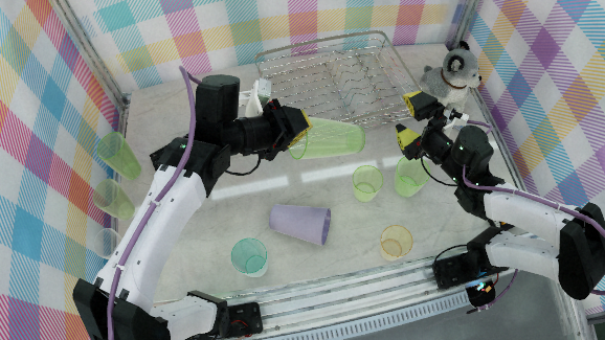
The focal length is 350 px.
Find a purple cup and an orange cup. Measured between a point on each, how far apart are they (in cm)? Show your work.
Purple cup: at (309, 220), depth ≈ 77.4 cm
Orange cup: at (398, 239), depth ≈ 82.7 cm
Gap across the image ≈ 21.1 cm
Depth gap = 82.7 - 77.4 = 5.3 cm
Total distance = √(gap across the image² + depth gap²) = √(21.1² + 5.3²) = 21.8 cm
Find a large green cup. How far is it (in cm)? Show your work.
Location: (323, 144)
Edge pixels: (325, 119), (328, 156)
Size in the image = √((328 - 325)² + (156 - 119)²) = 37 px
Physical size ≈ 7.2 cm
Depth = focal length × physical size / size in the image = 350 × 7.2 / 37 = 68.1 cm
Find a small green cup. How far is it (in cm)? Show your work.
Location: (365, 179)
Edge pixels: (367, 165), (367, 201)
Size in the image = 201 - 165 = 36 px
Physical size ≈ 8.7 cm
Depth = focal length × physical size / size in the image = 350 × 8.7 / 36 = 84.6 cm
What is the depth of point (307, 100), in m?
1.00
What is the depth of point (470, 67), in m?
0.82
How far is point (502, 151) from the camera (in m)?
1.02
